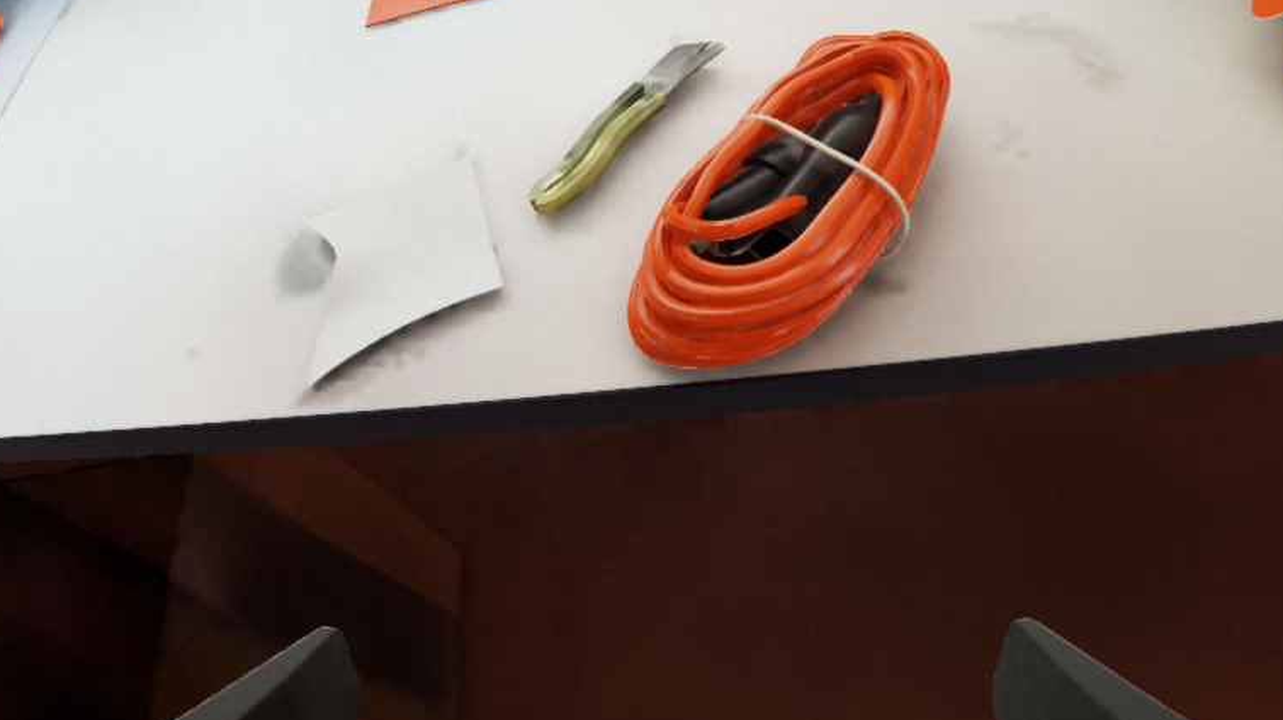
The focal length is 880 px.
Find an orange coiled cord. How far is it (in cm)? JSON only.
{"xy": [741, 311], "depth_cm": 26.1}
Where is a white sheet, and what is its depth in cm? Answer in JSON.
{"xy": [378, 250], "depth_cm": 32.5}
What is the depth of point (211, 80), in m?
0.40
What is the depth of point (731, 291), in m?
0.26
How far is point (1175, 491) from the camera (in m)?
0.98
